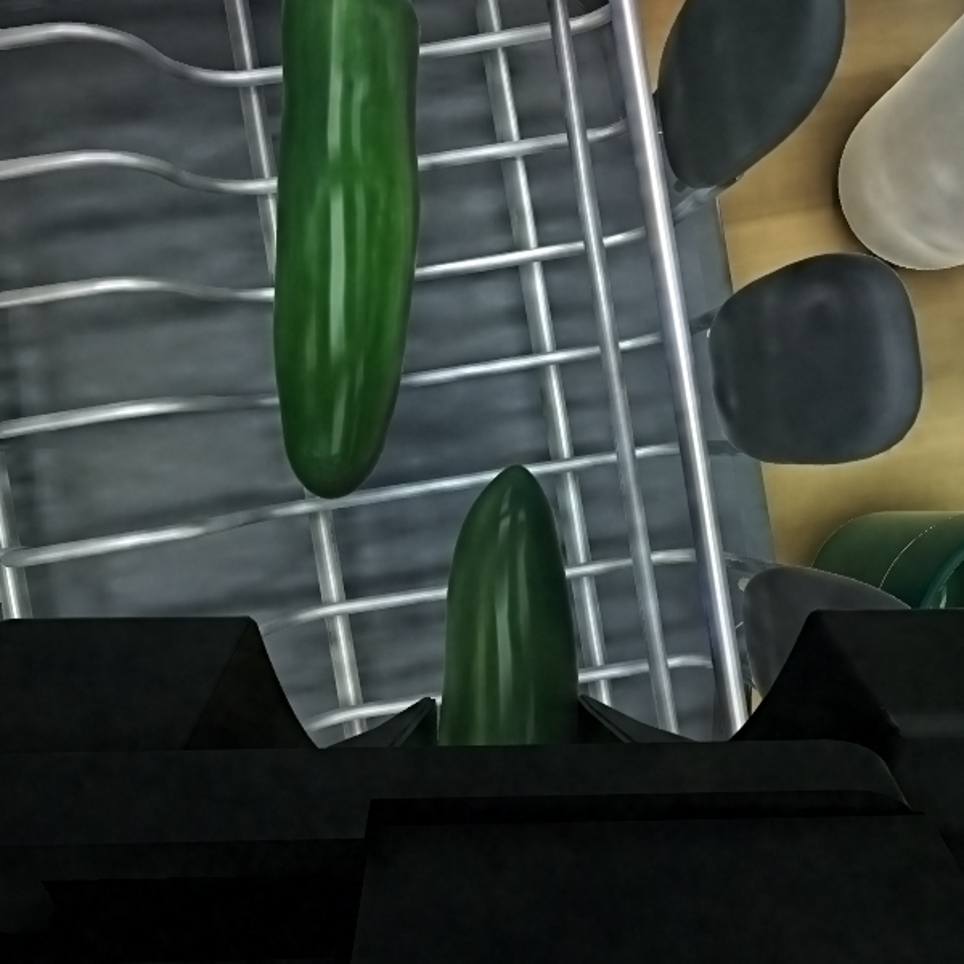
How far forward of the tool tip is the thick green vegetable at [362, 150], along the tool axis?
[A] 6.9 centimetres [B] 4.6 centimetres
[A]
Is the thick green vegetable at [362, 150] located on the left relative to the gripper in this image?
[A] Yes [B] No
[A]
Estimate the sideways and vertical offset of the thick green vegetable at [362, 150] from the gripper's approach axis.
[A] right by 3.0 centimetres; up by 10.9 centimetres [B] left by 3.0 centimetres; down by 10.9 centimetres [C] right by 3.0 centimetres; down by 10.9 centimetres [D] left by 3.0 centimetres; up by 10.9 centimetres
[D]
